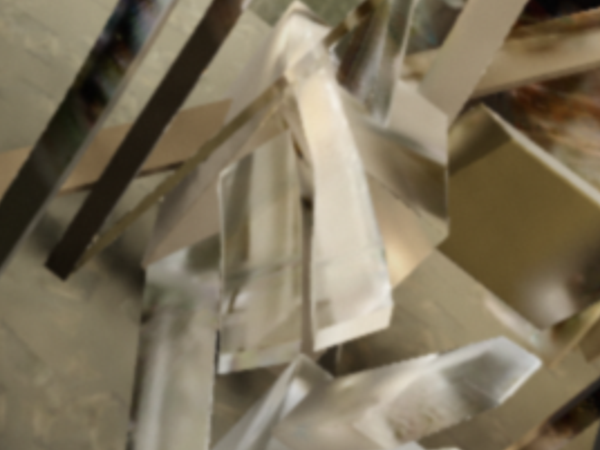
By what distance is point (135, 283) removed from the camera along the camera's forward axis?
1.949 meters

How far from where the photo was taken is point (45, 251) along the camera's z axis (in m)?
1.875

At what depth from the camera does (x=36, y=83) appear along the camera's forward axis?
84.02 inches

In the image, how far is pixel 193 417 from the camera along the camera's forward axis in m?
1.131

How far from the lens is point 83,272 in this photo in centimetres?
189.6

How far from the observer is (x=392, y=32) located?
5.391 feet

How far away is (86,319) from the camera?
1.834 metres
